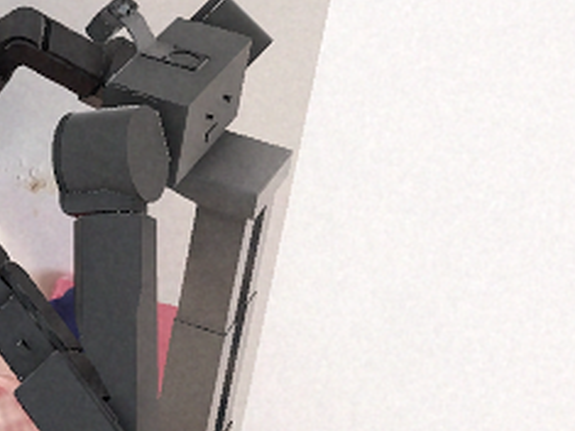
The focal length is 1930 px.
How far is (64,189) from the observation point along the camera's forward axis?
234.7 centimetres

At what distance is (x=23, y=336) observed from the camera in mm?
2352

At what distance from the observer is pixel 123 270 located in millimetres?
2306

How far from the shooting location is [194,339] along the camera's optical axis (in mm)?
2608

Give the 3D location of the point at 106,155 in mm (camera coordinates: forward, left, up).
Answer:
(2313, 217, 72)

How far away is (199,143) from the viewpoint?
2510 millimetres

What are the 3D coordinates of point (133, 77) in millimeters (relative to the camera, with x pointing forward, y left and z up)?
(2443, 195, 175)

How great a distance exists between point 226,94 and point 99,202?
0.317 meters

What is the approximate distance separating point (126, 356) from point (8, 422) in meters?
0.912

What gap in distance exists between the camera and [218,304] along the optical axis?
8.455ft

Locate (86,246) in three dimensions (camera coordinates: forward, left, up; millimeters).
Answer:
(2324, 242, -37)

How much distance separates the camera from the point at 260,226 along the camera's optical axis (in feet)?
8.589

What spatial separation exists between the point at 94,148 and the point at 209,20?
406 millimetres

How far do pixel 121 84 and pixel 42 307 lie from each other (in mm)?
296

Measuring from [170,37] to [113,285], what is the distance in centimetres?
41.9

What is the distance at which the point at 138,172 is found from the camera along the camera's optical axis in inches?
91.68

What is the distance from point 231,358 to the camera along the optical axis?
8.915ft
